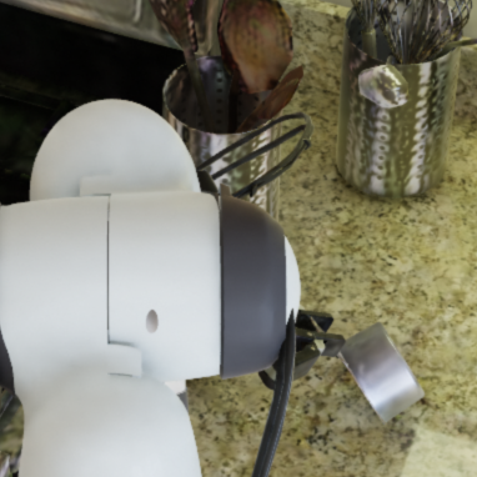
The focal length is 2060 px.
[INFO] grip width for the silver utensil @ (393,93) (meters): 0.04
